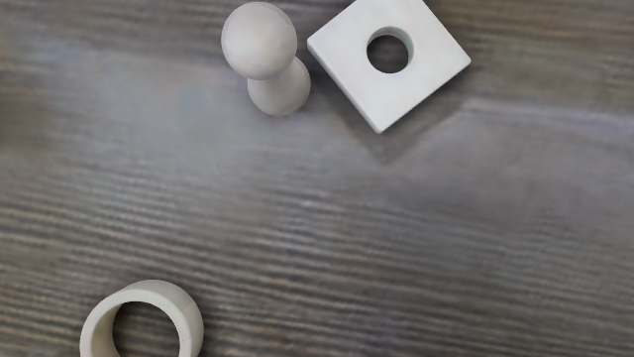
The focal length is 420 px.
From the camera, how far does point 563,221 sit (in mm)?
164

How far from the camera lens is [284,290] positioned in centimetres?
16.6

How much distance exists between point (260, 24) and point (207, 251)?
9.5 centimetres

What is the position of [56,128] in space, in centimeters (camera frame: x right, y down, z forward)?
(-10.3, -2.0, 16.8)

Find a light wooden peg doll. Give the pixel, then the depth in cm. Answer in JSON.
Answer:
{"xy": [264, 44], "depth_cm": 10.7}

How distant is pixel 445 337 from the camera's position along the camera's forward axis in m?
0.165

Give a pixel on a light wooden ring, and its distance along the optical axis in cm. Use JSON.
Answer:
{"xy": [182, 304], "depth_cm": 15.5}

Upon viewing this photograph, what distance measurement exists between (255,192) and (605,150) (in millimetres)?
137

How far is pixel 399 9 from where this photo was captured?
156 mm

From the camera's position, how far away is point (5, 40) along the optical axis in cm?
16.8

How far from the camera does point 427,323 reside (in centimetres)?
16.5

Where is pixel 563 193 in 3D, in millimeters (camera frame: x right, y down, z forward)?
(95, 6, 164)

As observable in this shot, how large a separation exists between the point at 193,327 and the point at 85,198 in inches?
2.63

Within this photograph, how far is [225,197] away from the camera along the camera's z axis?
0.546 ft

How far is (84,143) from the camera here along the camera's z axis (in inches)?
6.59

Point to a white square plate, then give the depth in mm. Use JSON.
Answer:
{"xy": [437, 49], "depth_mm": 156}

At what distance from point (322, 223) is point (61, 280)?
4.14 inches
